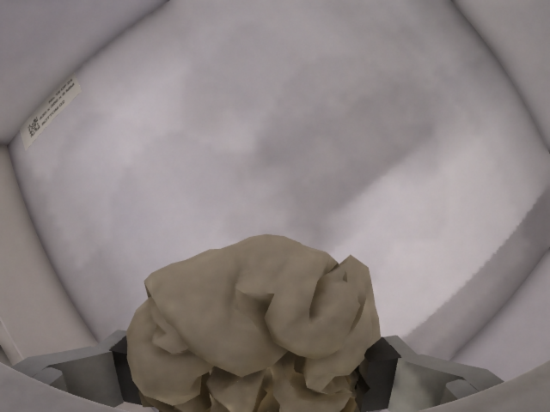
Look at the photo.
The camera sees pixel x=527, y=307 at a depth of 0.15 m.
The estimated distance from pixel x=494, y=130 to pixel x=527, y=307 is 0.14 m.
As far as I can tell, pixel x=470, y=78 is 0.17 m from the camera.
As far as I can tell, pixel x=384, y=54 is 0.17 m from the camera.
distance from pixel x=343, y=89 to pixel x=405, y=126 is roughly 0.05 m
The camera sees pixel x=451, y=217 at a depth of 0.17 m.
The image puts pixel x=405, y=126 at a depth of 0.17 m.
